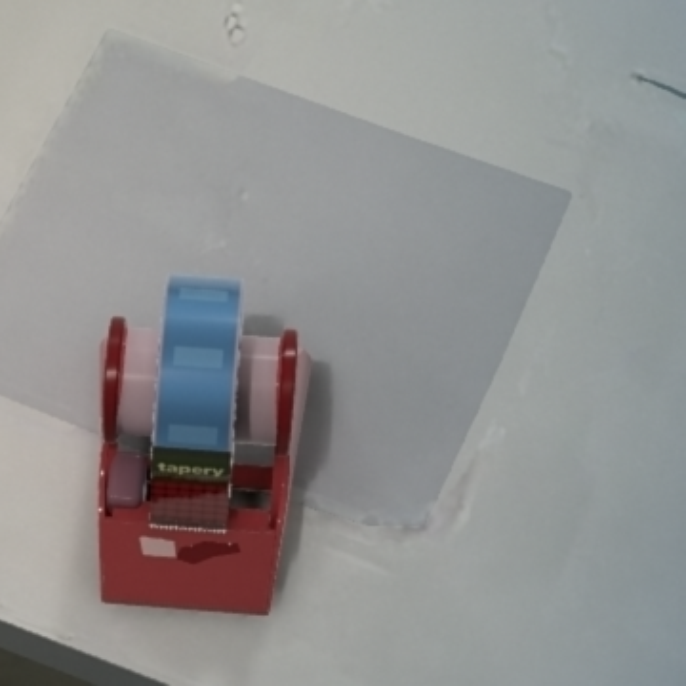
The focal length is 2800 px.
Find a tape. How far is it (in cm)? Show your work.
Position in the image: (187, 473)
Edges: (185, 609), (212, 276)
Apparent span = sqrt((212 - 185)^2 + (609 - 276)^2) = 334 px
Actual span ≈ 11.5 cm
Depth = focal length * actual span / apparent span = 2800 * 11.5 / 334 = 96.4 cm
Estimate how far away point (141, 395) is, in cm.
91.9
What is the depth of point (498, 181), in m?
1.018
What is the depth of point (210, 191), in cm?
102.0
